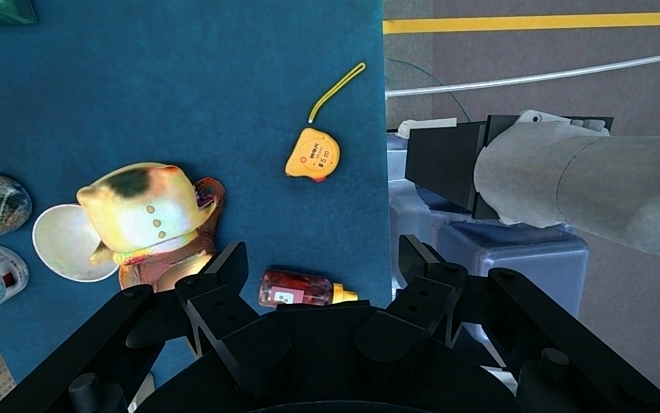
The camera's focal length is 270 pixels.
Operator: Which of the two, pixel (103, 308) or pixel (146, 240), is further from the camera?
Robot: pixel (146, 240)
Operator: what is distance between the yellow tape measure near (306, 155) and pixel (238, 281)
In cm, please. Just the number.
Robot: 27.8
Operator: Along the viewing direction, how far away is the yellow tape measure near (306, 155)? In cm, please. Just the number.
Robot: 38.6
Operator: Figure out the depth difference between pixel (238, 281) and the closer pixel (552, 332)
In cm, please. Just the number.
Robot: 6.2
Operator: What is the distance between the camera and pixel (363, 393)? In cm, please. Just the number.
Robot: 5.6
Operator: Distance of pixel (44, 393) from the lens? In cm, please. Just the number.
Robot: 5.8
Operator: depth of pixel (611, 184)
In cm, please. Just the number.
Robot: 25.2
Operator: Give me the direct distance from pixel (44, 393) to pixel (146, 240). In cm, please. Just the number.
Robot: 31.7
